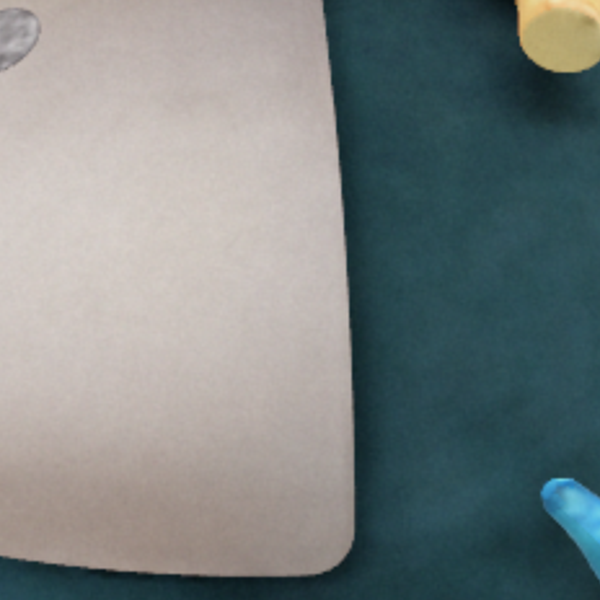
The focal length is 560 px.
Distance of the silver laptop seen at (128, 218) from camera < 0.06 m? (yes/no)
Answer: no
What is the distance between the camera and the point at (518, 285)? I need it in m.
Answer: approx. 0.156 m
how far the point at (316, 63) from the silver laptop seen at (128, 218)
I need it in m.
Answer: approx. 0.073 m
